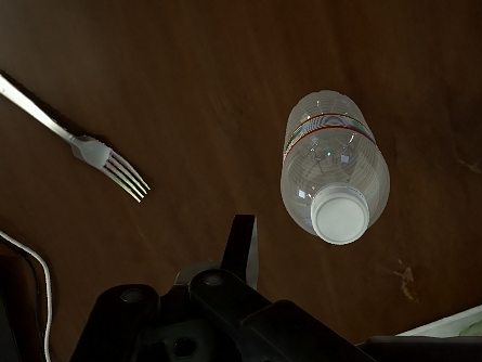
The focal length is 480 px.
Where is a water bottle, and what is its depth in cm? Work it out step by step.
Position in the image: (340, 144)
Endpoints: (282, 168), (381, 155)
Apparent size = √((381 − 282)² + (168 − 155)²) = 100 px
True size ≈ 5.5 cm
Distance = focal length × true size / apparent size = 480 × 5.5 / 100 = 26.4 cm
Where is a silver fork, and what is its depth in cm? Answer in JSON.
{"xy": [94, 152], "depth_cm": 42.6}
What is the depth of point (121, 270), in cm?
48.0
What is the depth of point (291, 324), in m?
0.093
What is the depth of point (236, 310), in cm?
10.3
